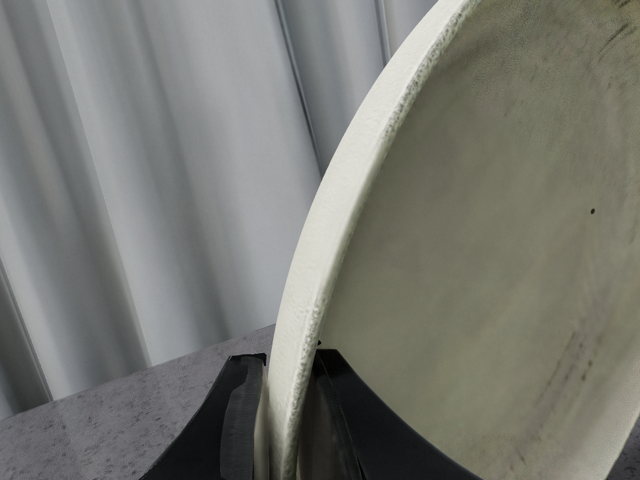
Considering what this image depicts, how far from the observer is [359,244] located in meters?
0.14

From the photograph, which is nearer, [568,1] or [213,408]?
[213,408]

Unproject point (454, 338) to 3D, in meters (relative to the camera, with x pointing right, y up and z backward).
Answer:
(0.038, -0.028, -0.179)

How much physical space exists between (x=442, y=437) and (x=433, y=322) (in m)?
0.04

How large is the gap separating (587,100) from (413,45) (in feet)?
0.37

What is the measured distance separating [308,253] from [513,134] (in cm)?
9.4

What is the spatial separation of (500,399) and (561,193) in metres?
0.07

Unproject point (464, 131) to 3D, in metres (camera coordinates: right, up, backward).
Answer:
(0.035, 0.027, -0.153)

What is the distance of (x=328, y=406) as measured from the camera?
0.292 ft

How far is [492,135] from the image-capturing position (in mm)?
163

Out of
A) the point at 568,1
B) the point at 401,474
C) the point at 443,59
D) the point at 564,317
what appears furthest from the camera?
the point at 564,317

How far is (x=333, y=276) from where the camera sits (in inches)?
3.70

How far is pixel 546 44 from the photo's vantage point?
0.547 ft

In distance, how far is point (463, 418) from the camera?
0.20 metres

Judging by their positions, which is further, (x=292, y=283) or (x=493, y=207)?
(x=493, y=207)

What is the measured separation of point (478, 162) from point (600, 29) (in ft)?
0.18

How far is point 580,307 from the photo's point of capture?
233mm

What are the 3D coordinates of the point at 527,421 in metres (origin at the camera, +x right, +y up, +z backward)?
(0.074, -0.065, -0.226)

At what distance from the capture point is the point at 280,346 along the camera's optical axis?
10.3cm

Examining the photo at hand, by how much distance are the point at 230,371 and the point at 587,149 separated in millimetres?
147

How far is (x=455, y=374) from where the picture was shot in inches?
7.28

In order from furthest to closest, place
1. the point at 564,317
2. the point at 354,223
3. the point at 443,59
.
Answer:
the point at 564,317 → the point at 443,59 → the point at 354,223

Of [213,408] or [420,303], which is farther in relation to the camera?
[420,303]
